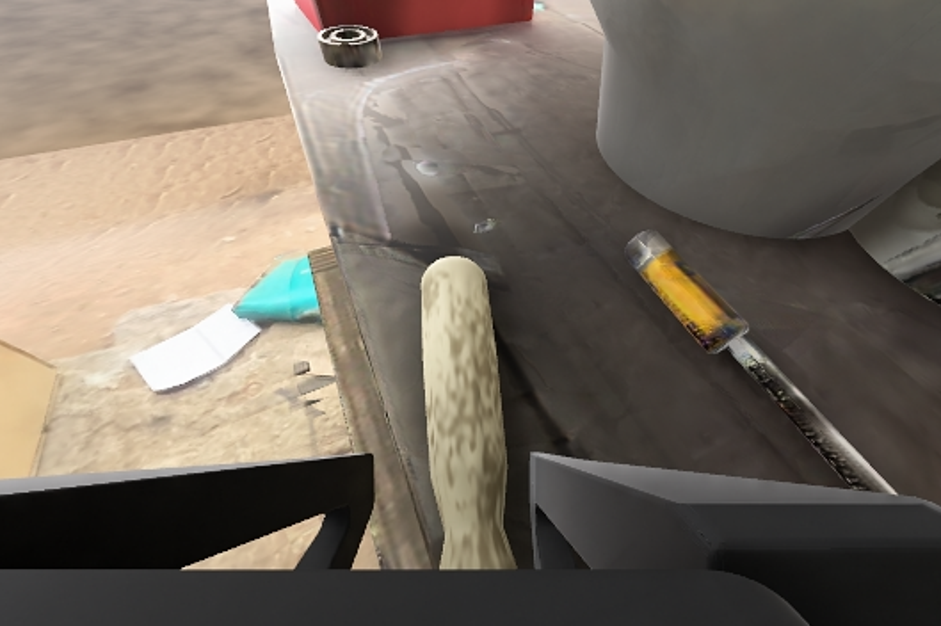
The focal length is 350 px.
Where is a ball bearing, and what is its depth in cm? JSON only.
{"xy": [340, 41], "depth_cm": 24.6}
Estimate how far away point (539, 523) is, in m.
0.077
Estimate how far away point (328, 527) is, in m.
0.076
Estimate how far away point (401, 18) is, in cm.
28.6
